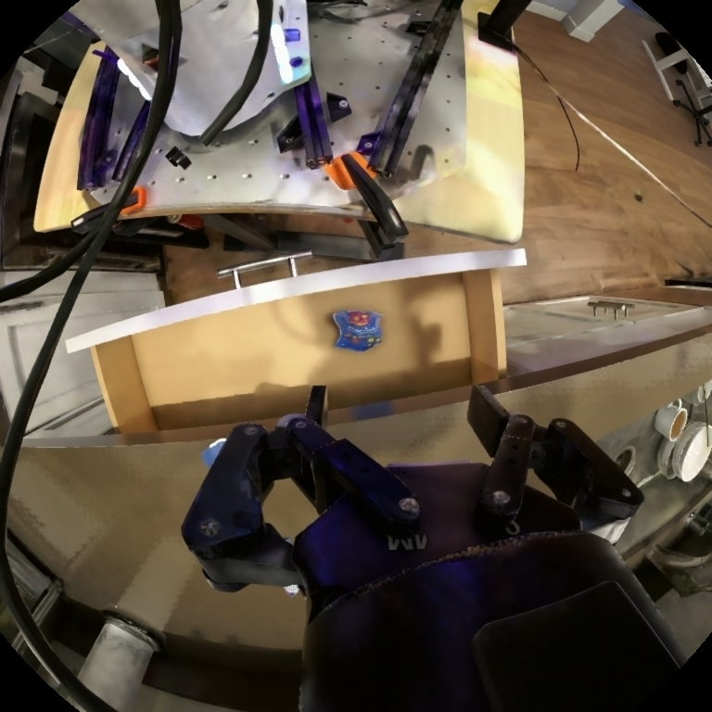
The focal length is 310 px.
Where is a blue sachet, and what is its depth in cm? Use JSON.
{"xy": [351, 324], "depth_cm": 40.1}
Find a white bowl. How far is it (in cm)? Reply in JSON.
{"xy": [690, 464], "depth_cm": 45.8}
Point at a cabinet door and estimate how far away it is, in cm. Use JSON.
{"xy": [630, 312], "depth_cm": 62.3}
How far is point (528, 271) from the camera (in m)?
1.176
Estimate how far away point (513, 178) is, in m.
0.286
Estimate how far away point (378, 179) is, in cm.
27.4
